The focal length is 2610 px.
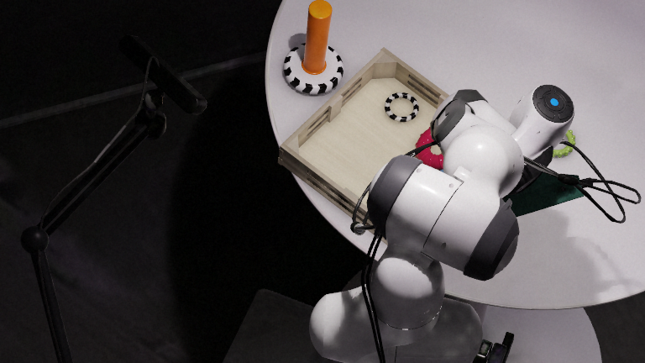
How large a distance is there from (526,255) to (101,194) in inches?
59.54

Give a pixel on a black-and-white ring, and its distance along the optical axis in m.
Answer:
(396, 118), 4.537 m

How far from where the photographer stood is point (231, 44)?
582.3 cm

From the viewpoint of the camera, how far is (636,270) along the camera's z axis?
4423 mm

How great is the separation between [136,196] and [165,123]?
1596 mm

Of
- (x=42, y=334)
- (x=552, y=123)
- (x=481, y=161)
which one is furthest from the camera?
(x=42, y=334)

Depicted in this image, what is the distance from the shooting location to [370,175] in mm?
4482

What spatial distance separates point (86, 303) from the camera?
554.0 centimetres

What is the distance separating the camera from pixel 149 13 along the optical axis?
18.408 ft

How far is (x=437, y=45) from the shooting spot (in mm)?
4640

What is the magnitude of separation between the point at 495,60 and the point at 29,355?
1.372 m

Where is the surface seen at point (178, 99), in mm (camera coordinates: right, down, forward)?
(-221, -126, 4009)

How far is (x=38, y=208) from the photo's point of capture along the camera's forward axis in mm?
5657

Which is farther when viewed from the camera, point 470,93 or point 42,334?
point 42,334

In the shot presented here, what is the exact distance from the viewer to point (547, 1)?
470.8cm

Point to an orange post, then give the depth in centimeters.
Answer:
(315, 63), 453.4 centimeters

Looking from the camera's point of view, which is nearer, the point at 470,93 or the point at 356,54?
the point at 470,93

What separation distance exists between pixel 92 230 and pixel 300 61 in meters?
1.202

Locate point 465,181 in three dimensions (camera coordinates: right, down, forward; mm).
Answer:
(198, -1, 3609)
